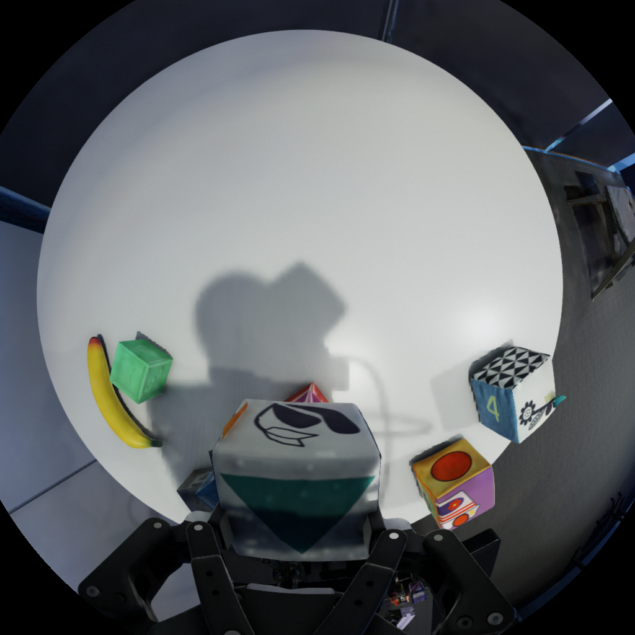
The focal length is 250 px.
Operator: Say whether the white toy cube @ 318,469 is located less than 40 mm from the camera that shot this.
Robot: no
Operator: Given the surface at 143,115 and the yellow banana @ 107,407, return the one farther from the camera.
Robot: the surface at 143,115
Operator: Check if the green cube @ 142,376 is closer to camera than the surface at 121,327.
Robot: yes
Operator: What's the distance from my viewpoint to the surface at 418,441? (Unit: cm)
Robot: roughly 27.6 cm
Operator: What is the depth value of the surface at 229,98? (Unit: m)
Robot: roughly 0.284 m
